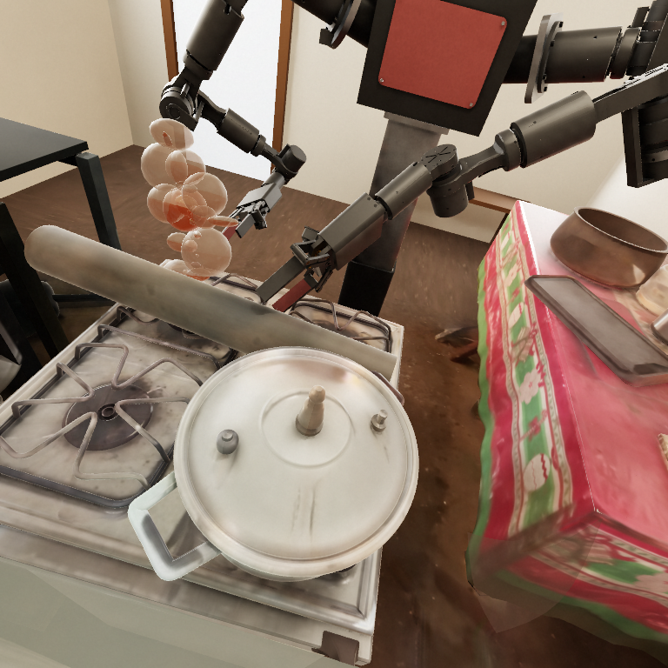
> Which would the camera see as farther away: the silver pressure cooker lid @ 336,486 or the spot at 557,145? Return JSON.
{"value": "spot at 557,145"}
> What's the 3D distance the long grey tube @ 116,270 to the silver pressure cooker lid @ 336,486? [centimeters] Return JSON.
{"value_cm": 46.0}
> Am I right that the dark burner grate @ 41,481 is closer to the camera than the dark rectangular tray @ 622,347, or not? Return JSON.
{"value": true}
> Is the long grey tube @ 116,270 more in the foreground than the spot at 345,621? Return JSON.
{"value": false}
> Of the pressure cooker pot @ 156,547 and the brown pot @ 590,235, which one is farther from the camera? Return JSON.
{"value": "brown pot"}
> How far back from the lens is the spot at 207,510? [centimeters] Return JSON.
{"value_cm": 30.6}
